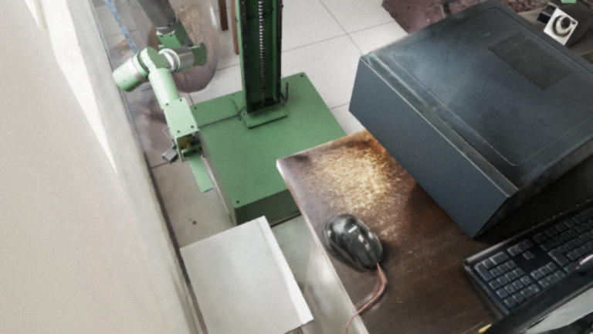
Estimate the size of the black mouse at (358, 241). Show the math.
Real size ≈ 12.1 cm
Endpoints: (334, 217), (378, 262)
Apparent size = sqrt((378 - 334)^2 + (262 - 217)^2) = 63 px
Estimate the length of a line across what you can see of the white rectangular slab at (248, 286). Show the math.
Real size ≈ 24.9 cm
Endpoints: (198, 306), (291, 270)
Apparent size = sqrt((291 - 198)^2 + (306 - 270)^2) = 100 px
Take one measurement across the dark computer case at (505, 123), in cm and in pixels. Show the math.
Real size ≈ 43.0 cm
Endpoints: (415, 30), (557, 178)
Apparent size = sqrt((557 - 415)^2 + (178 - 30)^2) = 205 px
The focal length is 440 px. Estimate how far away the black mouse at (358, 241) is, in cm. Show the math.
Depth = focal length * real size / apparent size = 440 * 12.1 / 63 = 84.5 cm
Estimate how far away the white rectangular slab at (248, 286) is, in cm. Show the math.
Depth = focal length * real size / apparent size = 440 * 24.9 / 100 = 109.6 cm
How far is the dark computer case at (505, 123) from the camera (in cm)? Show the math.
Depth = focal length * real size / apparent size = 440 * 43.0 / 205 = 92.3 cm
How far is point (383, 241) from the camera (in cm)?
87.4
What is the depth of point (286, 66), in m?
2.238
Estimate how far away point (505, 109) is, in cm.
86.2
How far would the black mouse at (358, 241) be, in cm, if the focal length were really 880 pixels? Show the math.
Depth = focal length * real size / apparent size = 880 * 12.1 / 63 = 169.0 cm
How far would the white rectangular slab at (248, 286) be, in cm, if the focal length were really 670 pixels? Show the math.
Depth = focal length * real size / apparent size = 670 * 24.9 / 100 = 166.8 cm
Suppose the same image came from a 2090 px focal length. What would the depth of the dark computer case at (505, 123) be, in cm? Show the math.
Depth = focal length * real size / apparent size = 2090 * 43.0 / 205 = 438.4 cm
